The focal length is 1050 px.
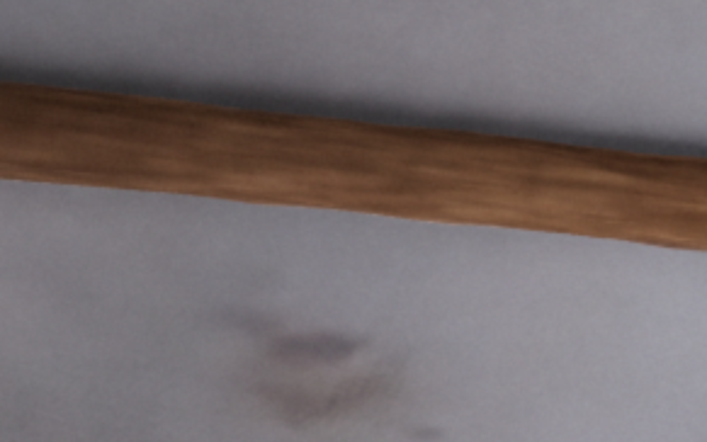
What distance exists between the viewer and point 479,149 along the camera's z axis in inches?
10.39

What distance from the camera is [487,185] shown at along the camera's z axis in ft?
0.859

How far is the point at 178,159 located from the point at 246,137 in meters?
0.017

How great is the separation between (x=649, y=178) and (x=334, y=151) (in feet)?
0.267

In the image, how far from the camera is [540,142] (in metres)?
0.270

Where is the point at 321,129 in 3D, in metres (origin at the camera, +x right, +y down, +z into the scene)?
(-0.008, -0.023, 0.262)

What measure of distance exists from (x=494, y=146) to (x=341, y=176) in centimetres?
4.0

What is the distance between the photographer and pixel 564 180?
0.264 m

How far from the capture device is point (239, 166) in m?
0.259

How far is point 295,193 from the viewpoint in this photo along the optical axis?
263 millimetres

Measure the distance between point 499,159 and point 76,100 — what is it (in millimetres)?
105

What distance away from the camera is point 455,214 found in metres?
0.267

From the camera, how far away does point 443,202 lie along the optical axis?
0.865 feet

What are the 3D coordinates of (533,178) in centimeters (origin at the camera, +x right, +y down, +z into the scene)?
(4.6, -1.1, 26.3)

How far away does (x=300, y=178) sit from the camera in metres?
0.260

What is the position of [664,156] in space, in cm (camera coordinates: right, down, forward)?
(8.2, -1.7, 27.1)
